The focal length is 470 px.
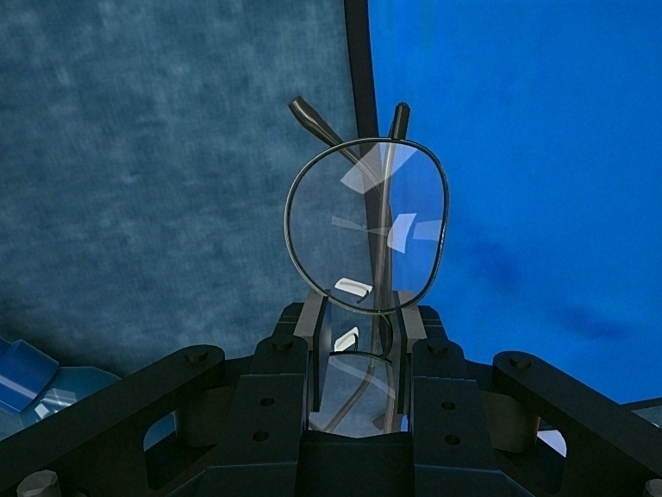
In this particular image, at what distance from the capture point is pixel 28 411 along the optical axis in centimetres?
21.2

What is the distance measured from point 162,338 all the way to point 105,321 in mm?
26

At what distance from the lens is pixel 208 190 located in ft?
0.686

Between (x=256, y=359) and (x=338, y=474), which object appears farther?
(x=256, y=359)

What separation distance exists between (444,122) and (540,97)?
0.142 ft

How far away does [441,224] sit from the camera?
126mm

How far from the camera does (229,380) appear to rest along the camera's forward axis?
108 millimetres

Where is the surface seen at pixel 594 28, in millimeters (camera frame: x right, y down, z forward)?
(109, -91, 187)

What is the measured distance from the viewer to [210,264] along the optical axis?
0.226 m

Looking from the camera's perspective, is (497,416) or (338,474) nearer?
(338,474)

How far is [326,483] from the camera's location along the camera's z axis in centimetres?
7.3

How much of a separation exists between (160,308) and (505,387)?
0.586 ft

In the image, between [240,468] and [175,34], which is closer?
[240,468]

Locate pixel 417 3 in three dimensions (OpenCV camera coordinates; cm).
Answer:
(3.3, -9.3, 17.8)

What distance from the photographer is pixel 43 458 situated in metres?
0.079

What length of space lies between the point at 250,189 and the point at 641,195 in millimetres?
191

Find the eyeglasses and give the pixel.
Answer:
[342, 228]

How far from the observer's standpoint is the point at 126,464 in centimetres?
9.0
